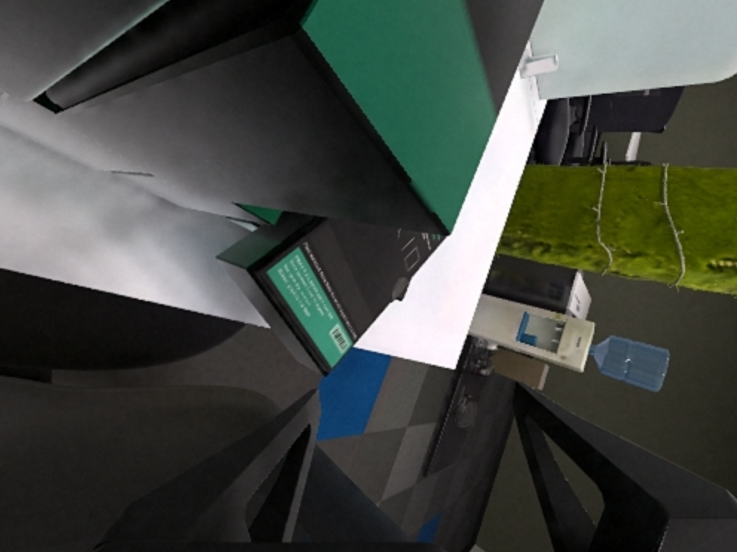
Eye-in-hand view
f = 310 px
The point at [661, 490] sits 0.059 metres from the camera.
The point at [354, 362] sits 1.539 metres from the camera.
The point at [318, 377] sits 1.381 metres from the camera.
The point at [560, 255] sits 1.078 metres from the camera.
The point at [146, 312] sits 0.442 metres from the camera.
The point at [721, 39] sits 0.385 metres from the camera.
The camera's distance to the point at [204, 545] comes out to 0.064 metres.
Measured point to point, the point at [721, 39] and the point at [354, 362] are 1.490 metres apart.
